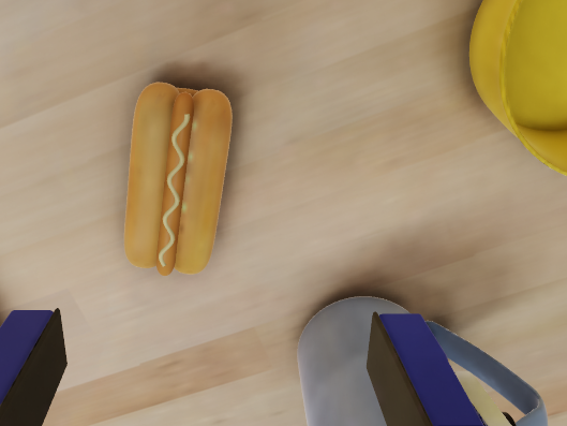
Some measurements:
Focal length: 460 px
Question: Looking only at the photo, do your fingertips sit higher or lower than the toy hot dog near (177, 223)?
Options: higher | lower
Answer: lower

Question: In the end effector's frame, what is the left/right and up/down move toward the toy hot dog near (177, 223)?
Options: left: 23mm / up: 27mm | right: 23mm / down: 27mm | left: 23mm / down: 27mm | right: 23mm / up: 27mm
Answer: left: 23mm / down: 27mm

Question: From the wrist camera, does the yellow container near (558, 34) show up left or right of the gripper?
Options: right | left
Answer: right

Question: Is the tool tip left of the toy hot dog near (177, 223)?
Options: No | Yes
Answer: No

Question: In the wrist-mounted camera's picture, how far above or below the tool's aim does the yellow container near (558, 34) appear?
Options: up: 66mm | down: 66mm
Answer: up: 66mm

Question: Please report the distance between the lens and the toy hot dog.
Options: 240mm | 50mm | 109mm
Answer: 240mm

